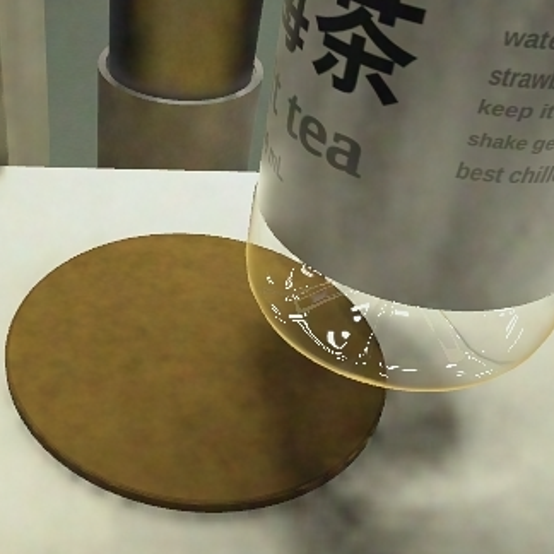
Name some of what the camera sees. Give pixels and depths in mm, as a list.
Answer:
- brown round coaster [151, 424]: 165 mm

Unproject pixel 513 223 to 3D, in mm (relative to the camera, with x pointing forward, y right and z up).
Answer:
(136, 36, 8)

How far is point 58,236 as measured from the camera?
0.707 feet

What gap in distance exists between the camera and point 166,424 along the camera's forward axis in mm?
166

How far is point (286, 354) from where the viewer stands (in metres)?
0.189

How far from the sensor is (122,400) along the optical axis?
0.555 ft

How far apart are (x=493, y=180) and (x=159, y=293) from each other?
94mm

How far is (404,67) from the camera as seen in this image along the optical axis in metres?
0.123

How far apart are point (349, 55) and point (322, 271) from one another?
3.9cm

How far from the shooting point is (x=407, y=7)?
0.119 m

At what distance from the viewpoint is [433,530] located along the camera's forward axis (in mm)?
161

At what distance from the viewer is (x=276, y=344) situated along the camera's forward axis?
7.54 inches

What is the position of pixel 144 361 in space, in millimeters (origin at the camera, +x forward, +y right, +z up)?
(180, -31, -20)

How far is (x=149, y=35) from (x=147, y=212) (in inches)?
19.92
